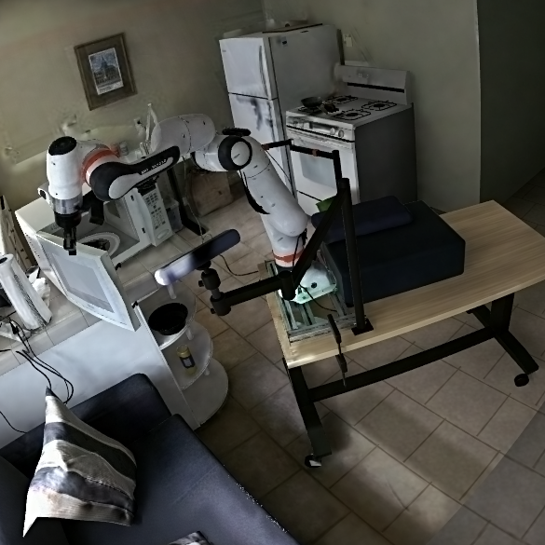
1. Which is the more distant of the paper towel roll at 6,269 and the striped pillow at 69,482?
paper towel roll
2. How far from the camera would you say pixel 199,401 is? (in m)
2.22
3. Ranking pixel 82,469 and pixel 25,208 by distance from the camera, which comes out farther?
pixel 25,208
4. What depth does the camera see pixel 136,333 at? (in m)
1.72
